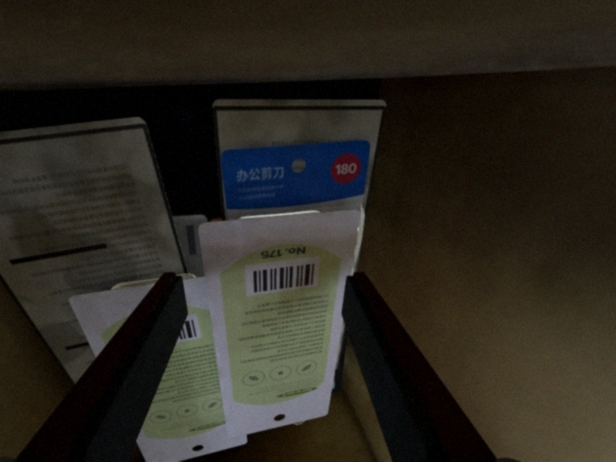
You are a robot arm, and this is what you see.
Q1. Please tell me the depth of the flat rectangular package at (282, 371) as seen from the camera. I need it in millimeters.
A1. Approximately 183 mm.

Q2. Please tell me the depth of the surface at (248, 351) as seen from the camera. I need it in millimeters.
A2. Approximately 164 mm.

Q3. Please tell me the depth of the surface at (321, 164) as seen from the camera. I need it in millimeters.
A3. Approximately 149 mm.

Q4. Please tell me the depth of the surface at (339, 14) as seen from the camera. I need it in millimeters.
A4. Approximately 18 mm.

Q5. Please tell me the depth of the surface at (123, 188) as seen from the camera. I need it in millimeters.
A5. Approximately 119 mm.

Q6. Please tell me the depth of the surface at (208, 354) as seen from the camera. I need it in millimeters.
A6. Approximately 170 mm.

